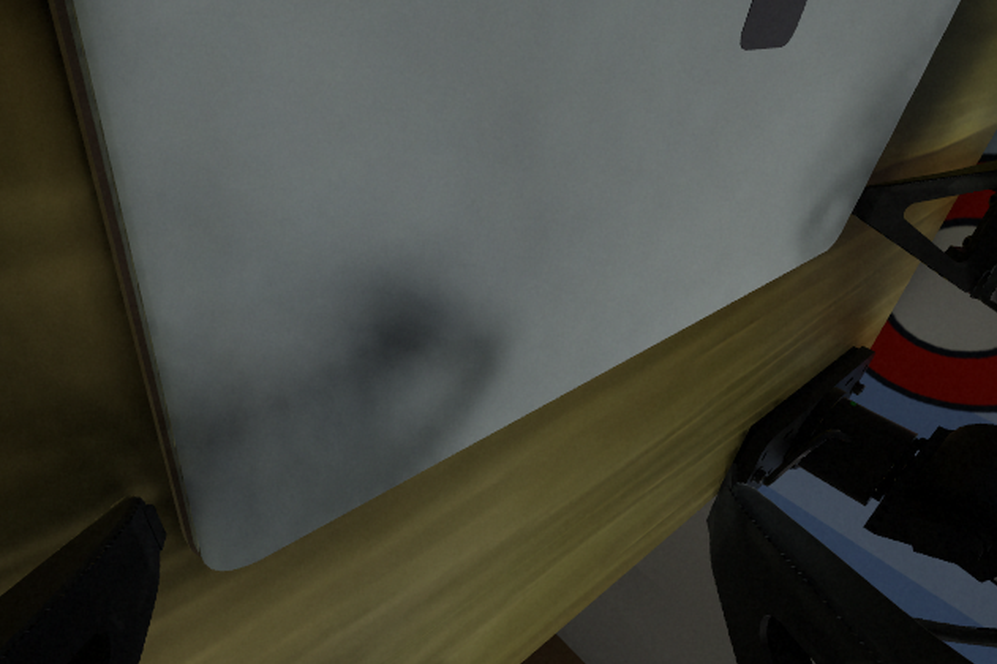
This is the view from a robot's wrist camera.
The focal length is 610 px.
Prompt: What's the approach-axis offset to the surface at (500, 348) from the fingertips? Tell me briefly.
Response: 4.9 cm ahead.

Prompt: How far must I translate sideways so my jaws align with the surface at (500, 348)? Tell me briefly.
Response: Looks like 1.4 cm right.

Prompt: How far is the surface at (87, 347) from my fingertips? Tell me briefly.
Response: About 6.0 cm.

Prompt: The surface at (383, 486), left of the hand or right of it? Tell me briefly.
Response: Left, that's it.

